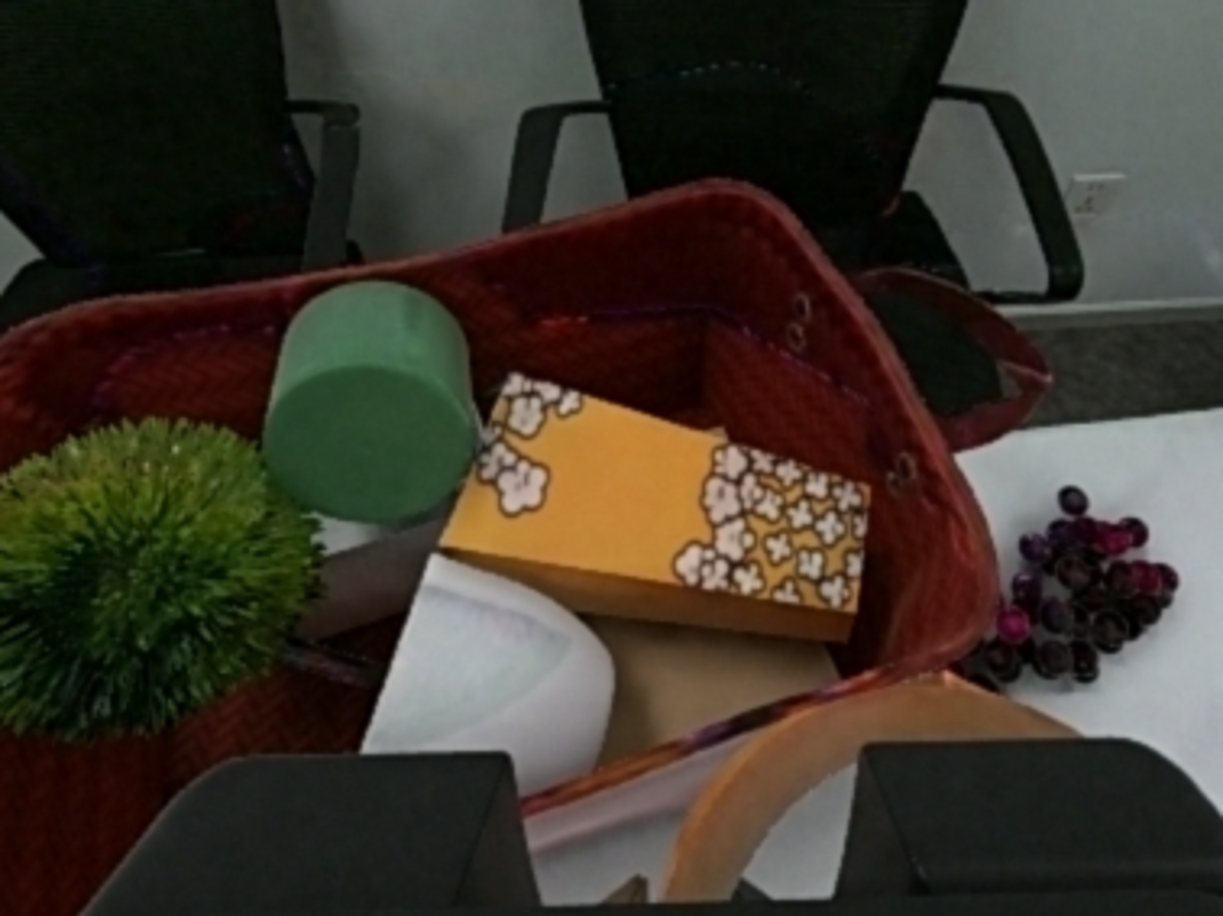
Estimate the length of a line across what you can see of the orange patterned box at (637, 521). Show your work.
Actual size ≈ 16.6 cm
Edges: (469, 468), (856, 592)
Size in the image = √((856 − 469)² + (592 − 468)²) = 406 px
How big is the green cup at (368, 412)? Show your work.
Actual size ≈ 10.7 cm
Edges: (368, 281), (368, 524)
Size in the image = 524 − 281 = 243 px
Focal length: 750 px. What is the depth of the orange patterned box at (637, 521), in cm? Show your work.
Distance from the camera = focal length × actual size ÷ size in the image = 750 × 16.6 ÷ 406 = 30.7 cm
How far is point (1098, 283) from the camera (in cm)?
142.2
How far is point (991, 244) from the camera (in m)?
1.321
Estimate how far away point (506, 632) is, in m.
0.274
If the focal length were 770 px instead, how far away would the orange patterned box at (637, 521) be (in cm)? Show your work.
Distance from the camera = focal length × actual size ÷ size in the image = 770 × 16.6 ÷ 406 = 31.5 cm
